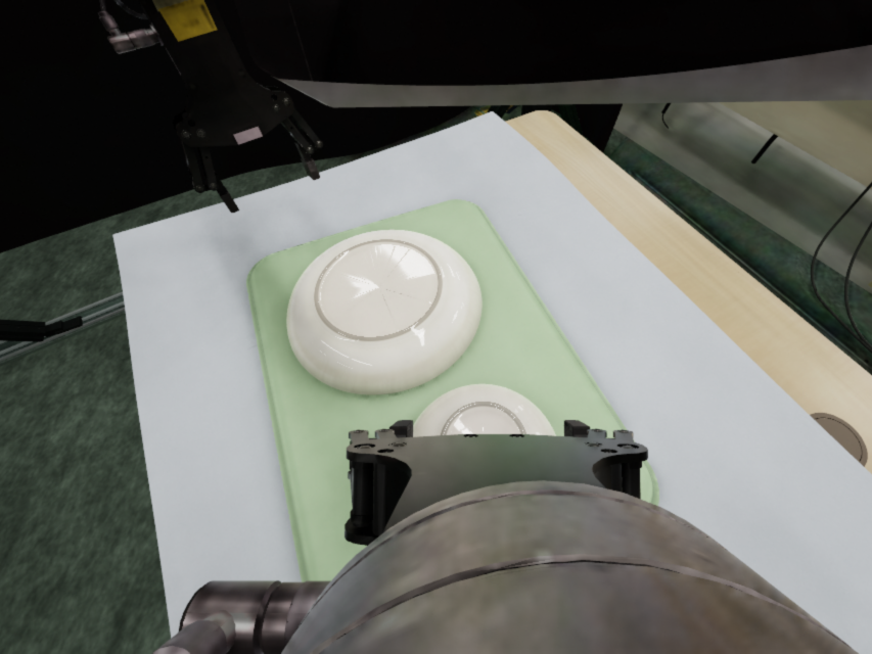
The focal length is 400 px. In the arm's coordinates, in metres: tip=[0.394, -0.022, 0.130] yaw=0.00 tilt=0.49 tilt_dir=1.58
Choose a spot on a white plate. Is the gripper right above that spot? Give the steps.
White plate: at (371, 326)
Where the gripper would land: (486, 468)
Gap right in the image: about -0.092 m
Gap up in the image: about 0.120 m
Image right, in the arm's axes = (cos(yaw), sin(yaw)) = (cos(0.00), sin(0.00)) = (1.000, 0.000)
Image up, in the arm's axes = (-sin(yaw), cos(yaw)) = (0.000, 1.000)
Move = gap right * image right + gap up * image up = -0.092 * (1.000, 0.000) + 0.120 * (0.000, 1.000) = (-0.092, 0.120) m
Target = tip + move = (0.394, -0.022) + (-0.092, 0.120) = (0.302, 0.098) m
Length of the move = sqrt((-0.092)^2 + 0.120^2) = 0.151 m
Lined up (within 0.02 m)? 0.151 >= 0.02, so no
